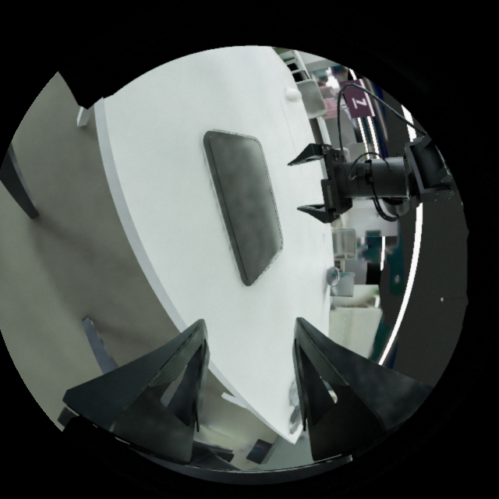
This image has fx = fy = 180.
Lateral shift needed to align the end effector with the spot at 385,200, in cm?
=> right 21.8 cm
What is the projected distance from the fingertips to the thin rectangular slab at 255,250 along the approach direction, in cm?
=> 19.1 cm
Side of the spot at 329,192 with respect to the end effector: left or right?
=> right
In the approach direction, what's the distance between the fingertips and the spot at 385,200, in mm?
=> 164 mm
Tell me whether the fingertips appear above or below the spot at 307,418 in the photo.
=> above
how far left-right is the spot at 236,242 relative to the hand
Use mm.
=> left 17 mm
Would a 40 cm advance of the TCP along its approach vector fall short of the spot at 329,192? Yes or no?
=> no
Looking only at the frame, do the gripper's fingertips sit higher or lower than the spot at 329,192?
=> lower
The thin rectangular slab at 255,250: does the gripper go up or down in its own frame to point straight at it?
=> down
